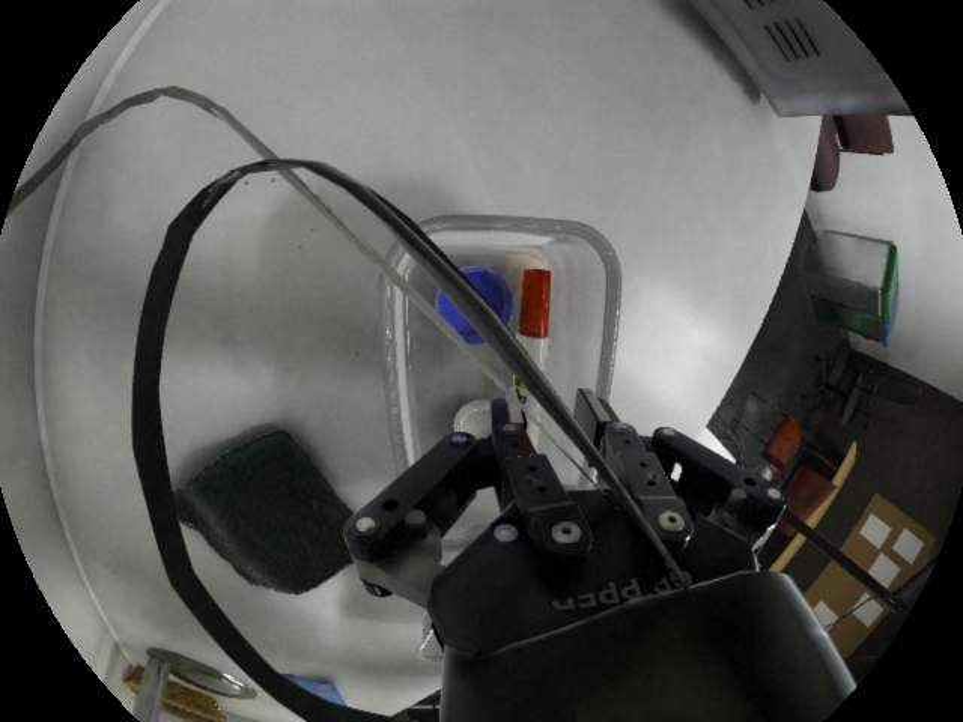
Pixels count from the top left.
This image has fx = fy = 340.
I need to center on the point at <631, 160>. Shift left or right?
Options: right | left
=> right
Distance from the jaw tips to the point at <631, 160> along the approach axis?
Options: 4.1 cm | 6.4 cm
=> 6.4 cm
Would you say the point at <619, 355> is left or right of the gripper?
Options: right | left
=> right
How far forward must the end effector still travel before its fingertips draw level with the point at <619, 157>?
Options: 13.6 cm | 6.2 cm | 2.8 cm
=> 6.2 cm
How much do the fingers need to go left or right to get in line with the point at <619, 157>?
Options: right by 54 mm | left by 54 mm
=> right by 54 mm
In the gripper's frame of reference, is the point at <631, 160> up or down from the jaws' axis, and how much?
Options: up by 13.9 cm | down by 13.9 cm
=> up by 13.9 cm
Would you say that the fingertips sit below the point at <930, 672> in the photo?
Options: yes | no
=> no
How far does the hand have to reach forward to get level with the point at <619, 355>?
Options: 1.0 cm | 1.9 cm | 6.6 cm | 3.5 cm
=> 6.6 cm
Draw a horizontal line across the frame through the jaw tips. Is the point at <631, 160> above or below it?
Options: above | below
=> above
